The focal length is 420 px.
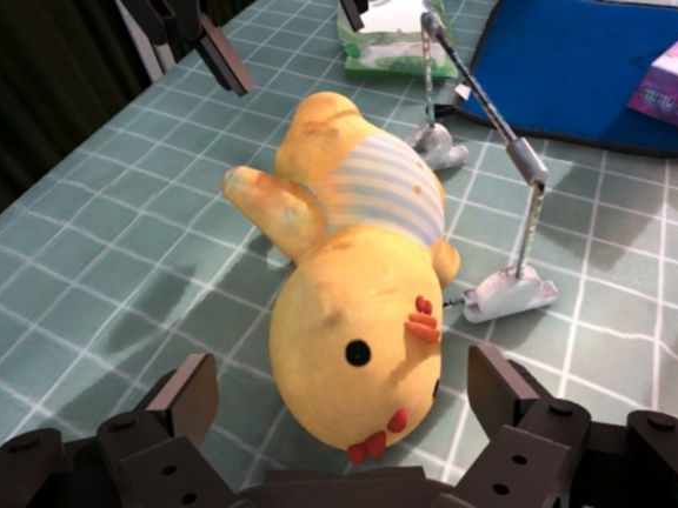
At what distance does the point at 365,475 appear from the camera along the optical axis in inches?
3.22

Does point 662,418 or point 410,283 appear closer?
point 662,418

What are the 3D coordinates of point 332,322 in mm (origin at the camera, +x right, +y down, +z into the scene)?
(-3, 29, 179)

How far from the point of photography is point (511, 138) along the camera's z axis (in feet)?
0.622

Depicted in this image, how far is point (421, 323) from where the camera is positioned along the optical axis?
185mm

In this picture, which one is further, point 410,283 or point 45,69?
point 45,69

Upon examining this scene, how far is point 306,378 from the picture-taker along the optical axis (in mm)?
178

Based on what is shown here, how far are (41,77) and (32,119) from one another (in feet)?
0.188

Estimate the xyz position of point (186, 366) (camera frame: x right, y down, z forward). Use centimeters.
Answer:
(-4.7, 3.4, 13.0)

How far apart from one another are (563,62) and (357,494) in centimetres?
49.6

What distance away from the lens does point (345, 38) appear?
500 mm

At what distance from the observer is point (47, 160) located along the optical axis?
60.7 centimetres

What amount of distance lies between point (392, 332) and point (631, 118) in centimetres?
35.2

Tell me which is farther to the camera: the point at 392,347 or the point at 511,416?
the point at 392,347

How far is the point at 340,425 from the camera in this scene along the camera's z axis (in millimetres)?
176

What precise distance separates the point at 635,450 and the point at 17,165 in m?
0.713

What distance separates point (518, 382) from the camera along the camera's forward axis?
0.113 m
